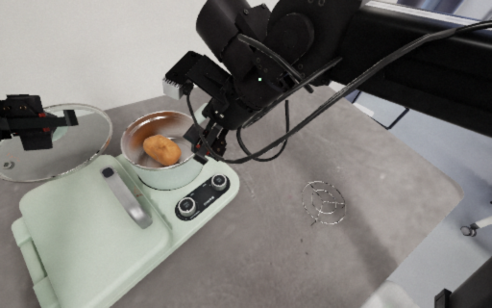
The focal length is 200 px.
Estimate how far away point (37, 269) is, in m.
0.308
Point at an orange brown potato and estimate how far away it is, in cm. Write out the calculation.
Pixel: (170, 150)
Opposite edges: (146, 138), (177, 159)
Apparent size = sqrt((177 - 146)^2 + (159 - 138)^2) = 37 px
Physical size ≈ 8.7 cm
Depth = focal length * physical size / apparent size = 200 * 8.7 / 37 = 47.0 cm
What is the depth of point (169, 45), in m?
0.594
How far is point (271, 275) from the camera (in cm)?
40.1
